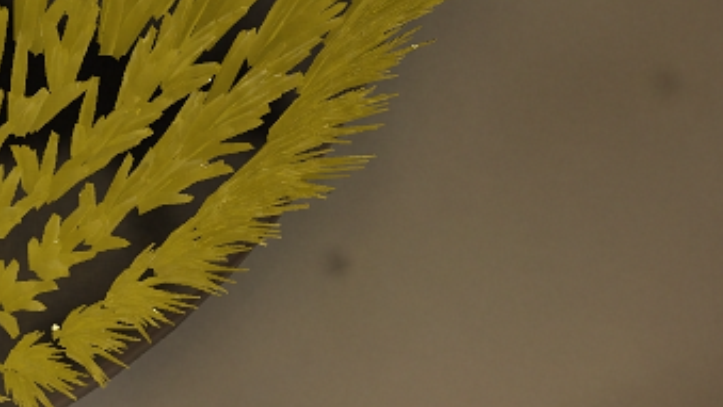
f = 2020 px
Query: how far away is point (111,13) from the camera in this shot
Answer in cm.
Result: 22.0
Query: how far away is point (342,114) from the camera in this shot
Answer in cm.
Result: 21.9
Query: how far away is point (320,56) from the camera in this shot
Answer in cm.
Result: 22.4
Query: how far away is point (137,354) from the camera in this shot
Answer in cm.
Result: 23.9
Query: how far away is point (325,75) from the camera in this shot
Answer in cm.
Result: 21.8
